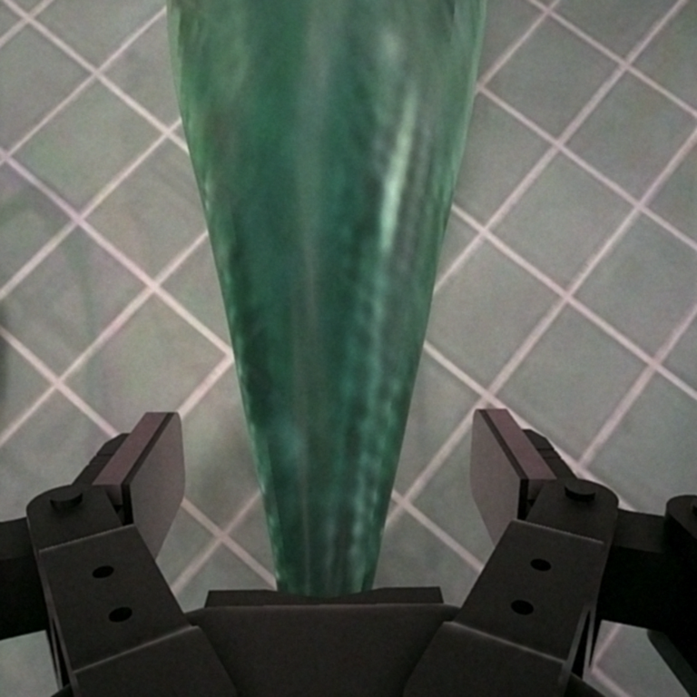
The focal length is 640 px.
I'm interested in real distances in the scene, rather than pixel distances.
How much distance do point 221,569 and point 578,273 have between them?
0.163m

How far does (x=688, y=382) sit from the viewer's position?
0.228 meters

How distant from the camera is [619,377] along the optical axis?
0.228 m

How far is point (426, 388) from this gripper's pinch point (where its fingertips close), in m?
0.081

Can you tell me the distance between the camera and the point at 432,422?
223mm

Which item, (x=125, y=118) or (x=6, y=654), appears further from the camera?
(x=125, y=118)

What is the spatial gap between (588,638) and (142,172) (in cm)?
21.8

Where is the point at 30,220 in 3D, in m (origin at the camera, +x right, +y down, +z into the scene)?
(-0.117, -0.047, 0.237)

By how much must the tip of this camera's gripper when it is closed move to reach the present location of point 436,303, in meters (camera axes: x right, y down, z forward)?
(0.037, -0.040, 0.081)

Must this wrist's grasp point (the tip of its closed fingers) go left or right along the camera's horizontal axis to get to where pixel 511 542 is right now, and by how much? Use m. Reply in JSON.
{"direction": "right", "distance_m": 0.026}

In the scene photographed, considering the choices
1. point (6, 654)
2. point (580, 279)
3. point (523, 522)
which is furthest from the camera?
point (580, 279)

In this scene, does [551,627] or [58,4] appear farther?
[58,4]

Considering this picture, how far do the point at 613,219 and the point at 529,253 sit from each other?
0.116 ft

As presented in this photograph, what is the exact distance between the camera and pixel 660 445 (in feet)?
0.731

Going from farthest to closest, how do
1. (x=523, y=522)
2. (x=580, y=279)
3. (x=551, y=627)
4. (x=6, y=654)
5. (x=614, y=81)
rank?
1. (x=614, y=81)
2. (x=580, y=279)
3. (x=6, y=654)
4. (x=523, y=522)
5. (x=551, y=627)

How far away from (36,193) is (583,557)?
231 mm

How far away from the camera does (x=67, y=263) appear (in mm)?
233

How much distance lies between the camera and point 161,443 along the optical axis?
13.2cm

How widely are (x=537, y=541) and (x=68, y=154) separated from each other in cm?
22.8

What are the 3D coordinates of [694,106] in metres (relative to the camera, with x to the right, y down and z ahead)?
(0.137, -0.096, 0.255)

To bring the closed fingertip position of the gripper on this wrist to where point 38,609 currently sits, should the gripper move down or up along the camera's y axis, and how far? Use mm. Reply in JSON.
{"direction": "down", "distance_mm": 18}

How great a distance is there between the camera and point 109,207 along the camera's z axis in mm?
239

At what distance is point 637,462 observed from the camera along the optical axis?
221 millimetres

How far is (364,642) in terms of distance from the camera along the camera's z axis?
0.075 metres

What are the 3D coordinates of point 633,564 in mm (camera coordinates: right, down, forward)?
(45, 34, 101)

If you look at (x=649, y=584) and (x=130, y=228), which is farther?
(x=130, y=228)

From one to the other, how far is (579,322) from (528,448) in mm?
121
